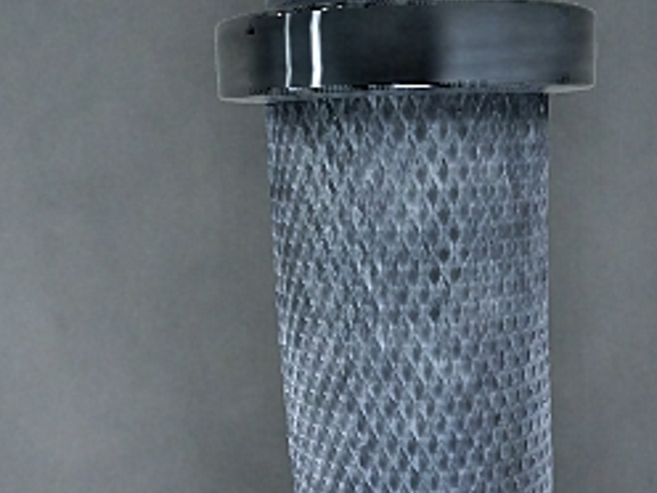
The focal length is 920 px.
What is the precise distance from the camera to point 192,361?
134mm

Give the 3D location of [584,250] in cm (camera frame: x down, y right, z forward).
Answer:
(0.1, 3.6, 12.7)

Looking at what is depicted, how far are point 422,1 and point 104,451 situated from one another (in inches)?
3.74

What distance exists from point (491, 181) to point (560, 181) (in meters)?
0.054

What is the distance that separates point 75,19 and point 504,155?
0.071m

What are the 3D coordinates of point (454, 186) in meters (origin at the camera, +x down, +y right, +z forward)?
(-0.005, 0.010, 0.073)

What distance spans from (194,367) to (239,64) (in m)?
0.068

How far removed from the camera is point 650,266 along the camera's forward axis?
12.7cm

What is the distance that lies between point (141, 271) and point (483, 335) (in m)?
0.068

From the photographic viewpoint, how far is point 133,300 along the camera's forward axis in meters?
0.132

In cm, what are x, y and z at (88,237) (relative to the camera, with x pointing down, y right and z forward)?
(-0.1, -3.3, 13.0)

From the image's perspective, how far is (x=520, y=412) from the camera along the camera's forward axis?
78 mm

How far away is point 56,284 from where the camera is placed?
0.434ft

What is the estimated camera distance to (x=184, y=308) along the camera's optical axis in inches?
5.20

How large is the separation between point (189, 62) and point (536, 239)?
62mm

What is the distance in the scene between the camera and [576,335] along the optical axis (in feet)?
0.427

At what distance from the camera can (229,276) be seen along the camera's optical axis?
0.131m

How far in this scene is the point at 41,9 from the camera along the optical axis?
0.404ft
